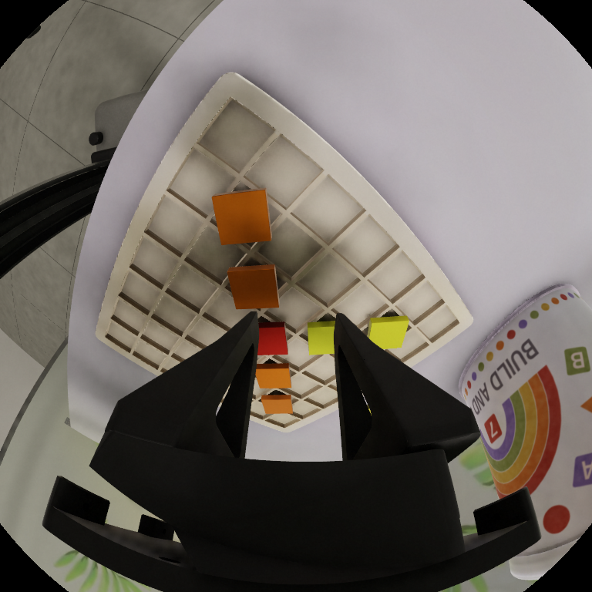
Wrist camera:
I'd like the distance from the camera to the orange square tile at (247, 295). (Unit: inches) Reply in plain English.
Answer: In camera coordinates, the orange square tile at (247, 295) has a depth of 5.6 inches.
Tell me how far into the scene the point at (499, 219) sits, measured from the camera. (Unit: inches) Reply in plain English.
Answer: In this image, the depth of the point at (499, 219) is roughly 4.8 inches.
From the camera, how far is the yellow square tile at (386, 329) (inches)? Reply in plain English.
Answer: The depth of the yellow square tile at (386, 329) is 6.2 inches.
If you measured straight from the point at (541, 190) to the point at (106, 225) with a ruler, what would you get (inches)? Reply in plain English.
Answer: Going straight from the point at (541, 190) to the point at (106, 225) covers 11.3 inches.
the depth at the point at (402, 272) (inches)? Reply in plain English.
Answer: Relative to the camera, the point at (402, 272) sits at a depth of 5.7 inches.
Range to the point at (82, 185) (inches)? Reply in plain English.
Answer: The depth of the point at (82, 185) is 14.3 inches.
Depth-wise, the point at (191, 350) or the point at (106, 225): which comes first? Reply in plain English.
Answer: Measured from the camera, the closer of the point at (191, 350) and the point at (106, 225) is the point at (106, 225).
